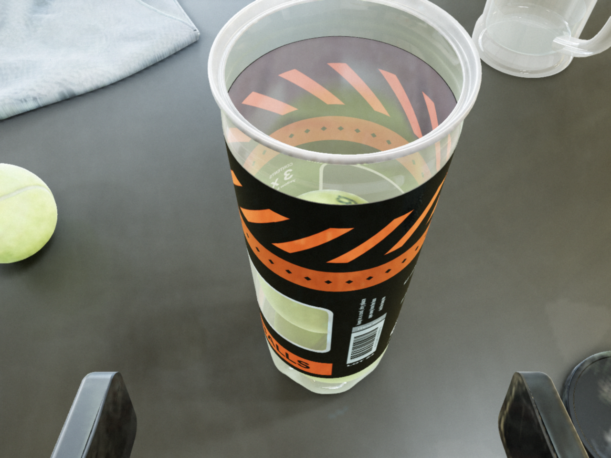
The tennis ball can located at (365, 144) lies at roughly 22.0 centimetres from the camera.
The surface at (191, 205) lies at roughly 38.3 centimetres from the camera.
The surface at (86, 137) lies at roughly 42.4 centimetres from the camera.
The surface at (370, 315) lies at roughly 20.5 centimetres from the camera.
